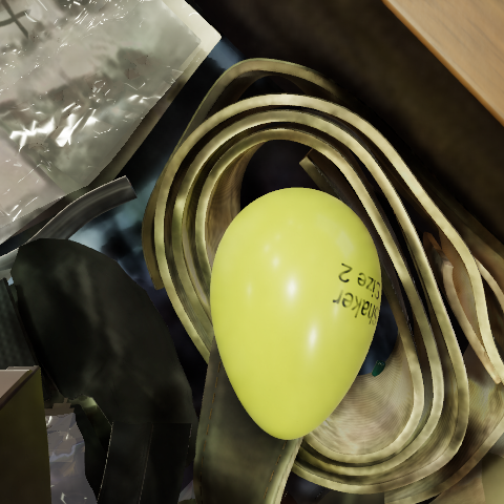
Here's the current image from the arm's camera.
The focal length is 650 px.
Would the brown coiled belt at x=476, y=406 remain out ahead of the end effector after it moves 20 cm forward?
no

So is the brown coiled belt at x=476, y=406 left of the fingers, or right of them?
right

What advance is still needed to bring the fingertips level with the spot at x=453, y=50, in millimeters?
30 mm

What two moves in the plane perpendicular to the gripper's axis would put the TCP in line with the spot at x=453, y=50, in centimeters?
right by 2.8 cm, then up by 5.2 cm

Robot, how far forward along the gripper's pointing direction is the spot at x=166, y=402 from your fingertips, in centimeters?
6.3 cm

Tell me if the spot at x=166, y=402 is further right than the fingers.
no

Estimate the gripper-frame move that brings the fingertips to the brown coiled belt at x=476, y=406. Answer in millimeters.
right by 55 mm, then down by 38 mm, then forward by 92 mm

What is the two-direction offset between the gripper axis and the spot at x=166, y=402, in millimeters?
left by 27 mm, then down by 24 mm

